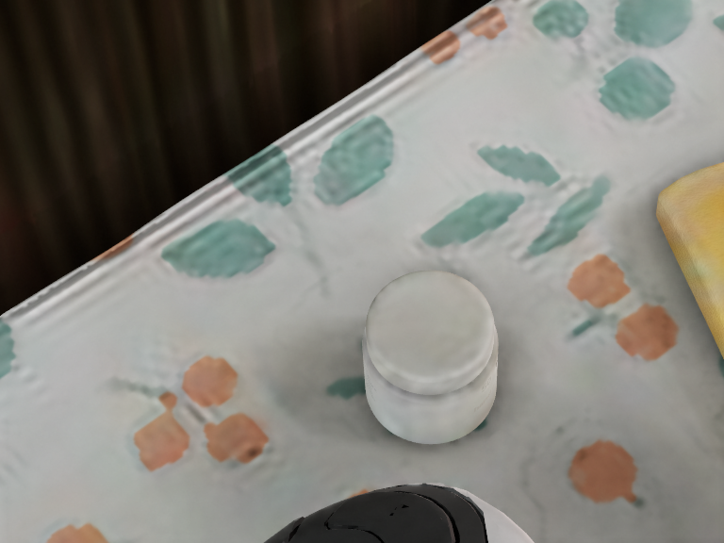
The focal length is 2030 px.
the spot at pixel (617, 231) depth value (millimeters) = 810
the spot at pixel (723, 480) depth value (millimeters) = 753
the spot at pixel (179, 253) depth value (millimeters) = 812
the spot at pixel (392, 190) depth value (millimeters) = 823
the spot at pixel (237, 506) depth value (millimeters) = 754
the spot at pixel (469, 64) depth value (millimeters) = 854
